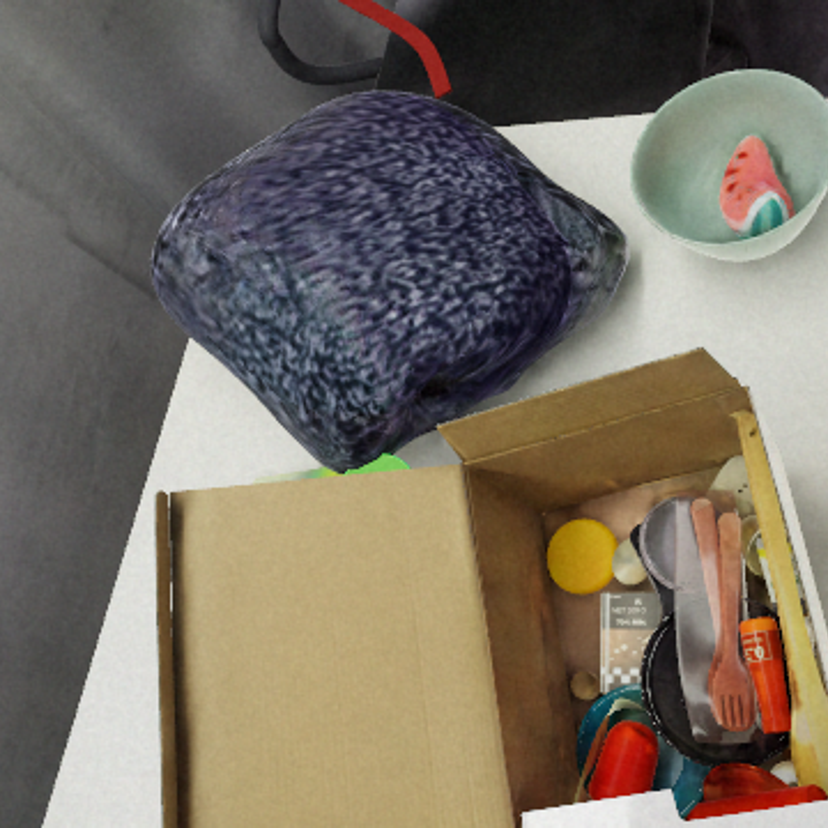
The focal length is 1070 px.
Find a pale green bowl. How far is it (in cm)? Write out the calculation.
Pixel: (670, 198)
Endpoints: (680, 243), (792, 75)
Size in the image = √((792 − 680)² + (243 − 75)²) = 202 px
Actual size ≈ 15.9 cm
Distance from the camera = focal length × actual size ÷ size in the image = 1070 × 15.9 ÷ 202 = 84.2 cm
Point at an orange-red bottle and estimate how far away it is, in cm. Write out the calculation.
Pixel: (769, 647)
Endpoints: (756, 618), (779, 733)
Size in the image = √((779 − 756)² + (733 − 618)²) = 117 px
Actual size ≈ 7.6 cm
Distance from the camera = focal length × actual size ÷ size in the image = 1070 × 7.6 ÷ 117 = 69.5 cm
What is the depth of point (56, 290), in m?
1.27
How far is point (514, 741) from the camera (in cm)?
68.0
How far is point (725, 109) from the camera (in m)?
0.91
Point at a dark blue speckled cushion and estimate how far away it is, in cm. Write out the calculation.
Pixel: (403, 217)
Endpoints: (253, 395), (508, 140)
Size in the image = √((508 − 253)² + (395 − 140)²) = 361 px
Actual size ≈ 30.9 cm
Distance from the camera = focal length × actual size ÷ size in the image = 1070 × 30.9 ÷ 361 = 91.6 cm
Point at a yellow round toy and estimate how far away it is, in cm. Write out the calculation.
Pixel: (589, 546)
Endpoints: (583, 519), (583, 592)
Size in the image = 592 − 519 = 73 px
Actual size ≈ 5.7 cm
Distance from the camera = focal length × actual size ÷ size in the image = 1070 × 5.7 ÷ 73 = 83.5 cm
